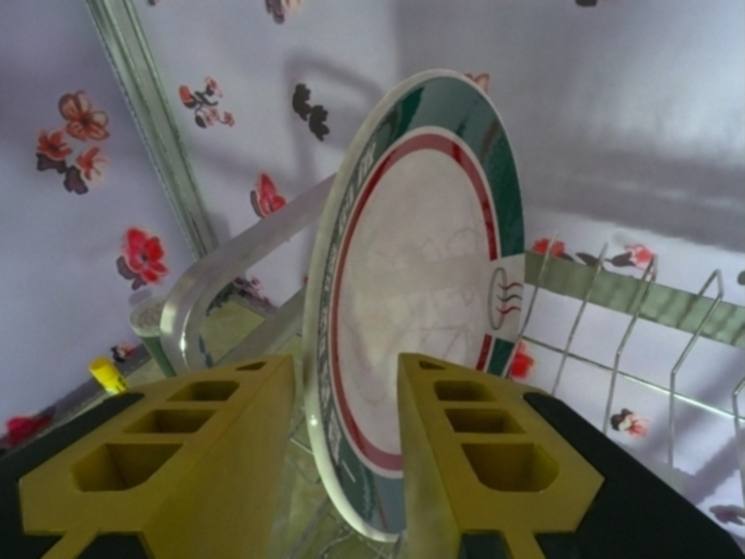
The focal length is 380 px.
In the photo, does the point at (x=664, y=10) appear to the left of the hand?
Nope
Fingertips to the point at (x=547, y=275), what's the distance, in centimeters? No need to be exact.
About 23 cm from the point at (x=547, y=275).
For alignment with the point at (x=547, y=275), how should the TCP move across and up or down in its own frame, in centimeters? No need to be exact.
To center the point at (x=547, y=275) on the tool axis, the gripper moves 14 cm right and 6 cm down.
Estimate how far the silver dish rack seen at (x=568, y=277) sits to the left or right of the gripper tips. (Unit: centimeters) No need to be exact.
For the silver dish rack seen at (x=568, y=277): 15 cm right.
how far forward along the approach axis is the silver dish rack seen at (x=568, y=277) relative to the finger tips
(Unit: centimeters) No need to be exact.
Looks like 17 cm.
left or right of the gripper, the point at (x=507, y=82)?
Easy: right.
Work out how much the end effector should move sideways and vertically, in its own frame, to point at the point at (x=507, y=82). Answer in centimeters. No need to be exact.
To line the gripper up with the point at (x=507, y=82) in its own frame, it should move 12 cm right and 7 cm up.
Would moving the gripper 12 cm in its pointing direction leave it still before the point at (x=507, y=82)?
Yep
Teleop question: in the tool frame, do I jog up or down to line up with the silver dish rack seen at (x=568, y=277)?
In the gripper's frame, the vertical direction toward the silver dish rack seen at (x=568, y=277) is down.
